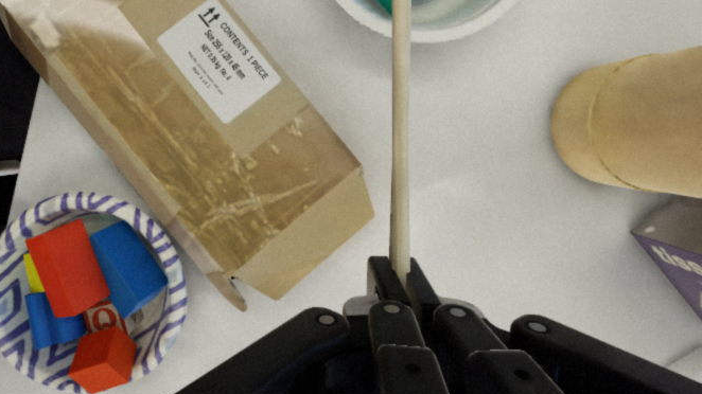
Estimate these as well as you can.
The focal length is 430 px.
From end to end, how long is the long blue block at x=140, y=268 in m? -> 0.063 m
Please report the distance between the lens and the red cube at x=99, y=357. [m] -> 0.296 m
Depth reading at the long red block at x=81, y=288 in m? -> 0.298 m
